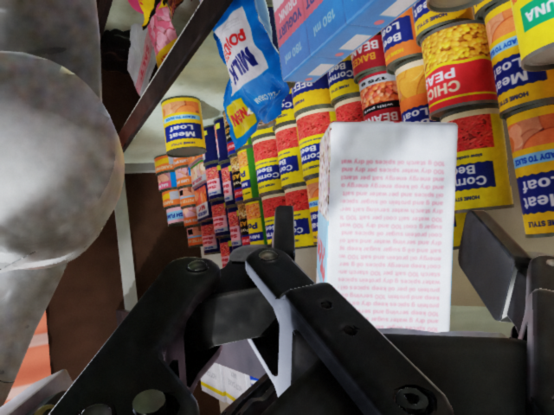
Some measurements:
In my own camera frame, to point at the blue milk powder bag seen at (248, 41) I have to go up.
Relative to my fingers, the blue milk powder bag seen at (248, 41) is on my left.
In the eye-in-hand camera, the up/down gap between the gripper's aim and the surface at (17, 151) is 1.7 cm up.
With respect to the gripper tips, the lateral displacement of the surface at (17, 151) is 15.0 cm to the left.
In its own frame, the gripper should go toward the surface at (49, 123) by 14.1 cm to the left and 2.7 cm up.
